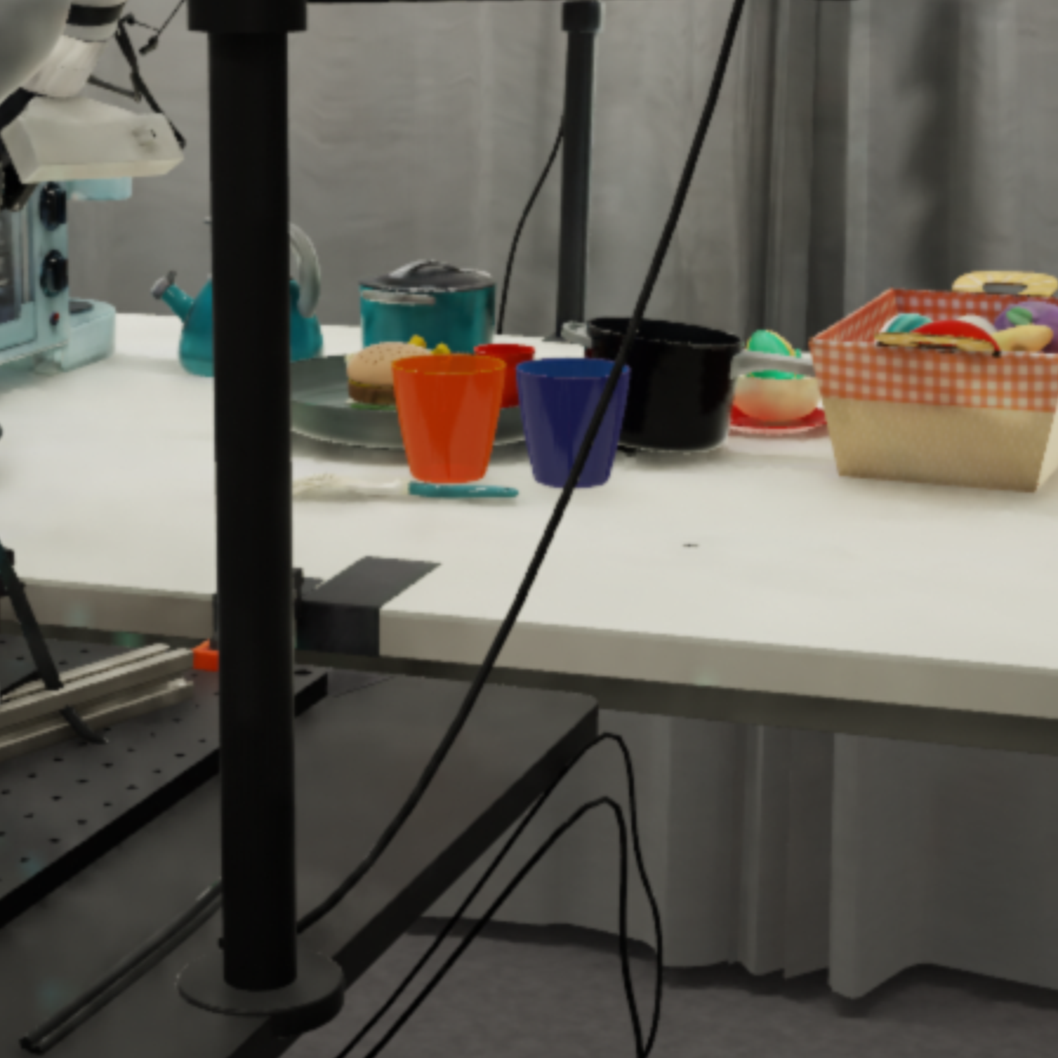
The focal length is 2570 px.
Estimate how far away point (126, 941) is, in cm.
101.9
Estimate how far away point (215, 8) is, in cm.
88.4
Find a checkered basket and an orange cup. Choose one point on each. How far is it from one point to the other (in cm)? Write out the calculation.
Checkered basket: pixel (924, 437), depth ~ 173.7 cm
Orange cup: pixel (455, 399), depth ~ 171.2 cm
Difference in the image plane ~ 31.7 cm
Depth difference = 173.7 - 171.2 = 2.5 cm
Straight-line distance = sqrt(difference in the image plane**2 + depth difference**2) = sqrt(31.7**2 + 2.5**2) = 31.8 cm
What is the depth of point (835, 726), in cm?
142.6
